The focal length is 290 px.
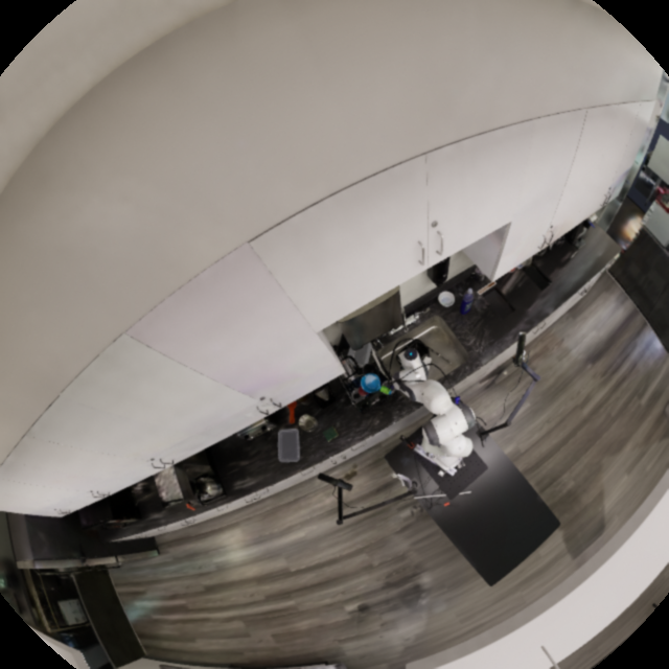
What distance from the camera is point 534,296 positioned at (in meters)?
1.800

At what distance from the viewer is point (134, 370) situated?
732mm

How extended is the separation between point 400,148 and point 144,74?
547 millimetres

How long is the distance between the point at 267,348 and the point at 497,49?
1.135 m

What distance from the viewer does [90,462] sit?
101.9 cm

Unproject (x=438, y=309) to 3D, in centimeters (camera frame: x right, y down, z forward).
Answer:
(73.5, -17.4, 196.6)

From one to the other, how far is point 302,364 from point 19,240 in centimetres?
105.2

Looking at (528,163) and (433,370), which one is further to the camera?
(433,370)

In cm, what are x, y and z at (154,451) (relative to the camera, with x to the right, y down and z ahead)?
(-93.5, 60.4, 122.6)

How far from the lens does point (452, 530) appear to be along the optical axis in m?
1.394

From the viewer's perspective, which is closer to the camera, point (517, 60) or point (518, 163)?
point (517, 60)

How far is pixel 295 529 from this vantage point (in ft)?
7.683

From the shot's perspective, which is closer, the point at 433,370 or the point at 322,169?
the point at 322,169

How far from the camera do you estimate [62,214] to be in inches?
12.85

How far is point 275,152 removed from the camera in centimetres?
46.6

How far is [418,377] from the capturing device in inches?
53.36

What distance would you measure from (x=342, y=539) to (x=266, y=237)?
8.663 feet

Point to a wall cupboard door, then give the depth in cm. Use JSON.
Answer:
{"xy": [391, 235], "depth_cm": 80.1}
